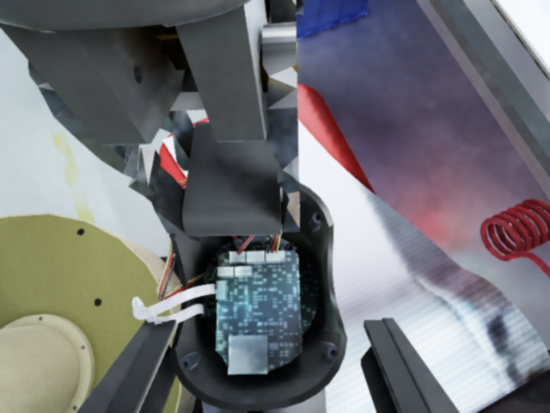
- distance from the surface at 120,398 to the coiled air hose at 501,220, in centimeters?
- around 47.9 cm
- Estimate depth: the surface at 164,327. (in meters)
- around 0.139 m
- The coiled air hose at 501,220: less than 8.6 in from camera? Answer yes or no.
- no
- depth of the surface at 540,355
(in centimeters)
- around 42.6 cm
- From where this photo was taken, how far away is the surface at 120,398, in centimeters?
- around 10.5 cm
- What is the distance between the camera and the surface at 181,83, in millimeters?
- around 66 mm
